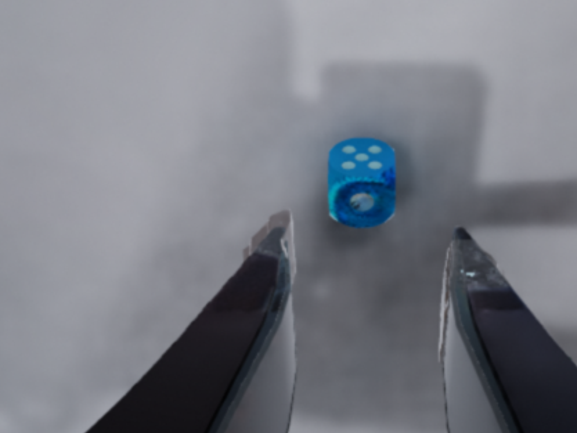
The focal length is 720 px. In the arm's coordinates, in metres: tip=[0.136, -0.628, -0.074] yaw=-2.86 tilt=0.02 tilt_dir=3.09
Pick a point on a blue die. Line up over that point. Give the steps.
Blue die: at (361, 181)
Where the gripper would land: (370, 195)
Error right in the image ≈ -0.002 m
Error up in the image ≈ 0.005 m
Image right, in the arm's axes = (cos(yaw), sin(yaw)) = (cos(-2.86), sin(-2.86)) = (-0.961, -0.278)
Image up, in the arm's axes = (-sin(yaw), cos(yaw)) = (0.278, -0.961)
Move = error right * image right + error up * image up = -0.002 * (-0.961, -0.278) + 0.005 * (0.278, -0.961) = (0.003, -0.004) m
Target = tip + move = (0.136, -0.628) + (0.003, -0.004) = (0.139, -0.632) m
Length of the move = sqrt(0.003^2 + (-0.004)^2) = 0.005 m
Already lined up (within 0.02 m)? 0.005 < 0.02, so yes
